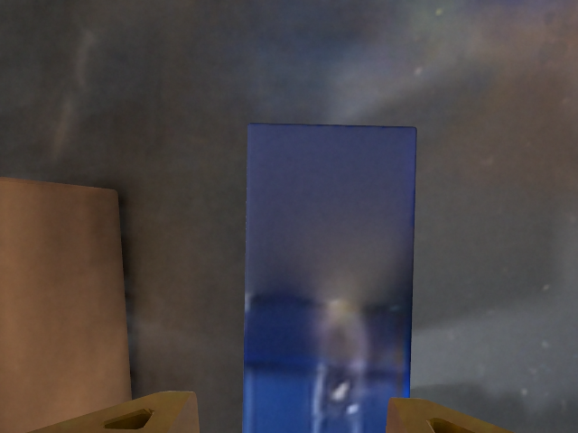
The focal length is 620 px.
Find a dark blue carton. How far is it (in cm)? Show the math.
Position in the image: (339, 373)
Edges: (244, 277), (412, 281)
Size in pixels = √((412 - 244)² + (281 - 277)²) = 168 px
Real size ≈ 5.0 cm
Depth = focal length × real size / size in pixels = 620 × 5.0 / 168 = 18.5 cm
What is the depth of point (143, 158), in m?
0.350
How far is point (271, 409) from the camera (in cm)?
18.4
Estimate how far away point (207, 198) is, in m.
0.352
